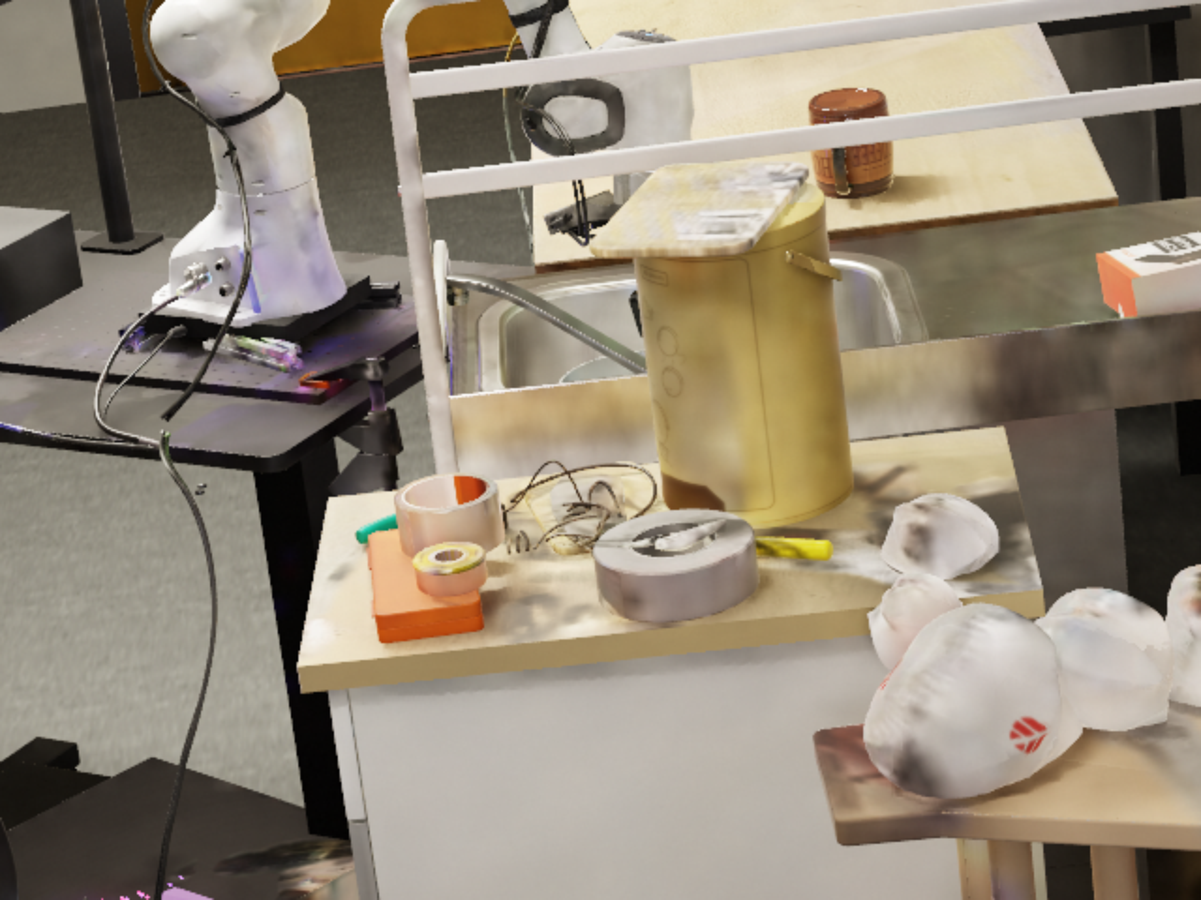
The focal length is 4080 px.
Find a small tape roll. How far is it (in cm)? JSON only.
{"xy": [466, 561], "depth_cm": 358.6}
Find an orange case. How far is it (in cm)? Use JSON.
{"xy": [406, 617], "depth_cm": 356.5}
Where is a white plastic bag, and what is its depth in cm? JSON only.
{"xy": [976, 700], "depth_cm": 329.3}
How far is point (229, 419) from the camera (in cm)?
440.0
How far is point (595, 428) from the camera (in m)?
3.980
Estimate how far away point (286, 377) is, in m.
4.465
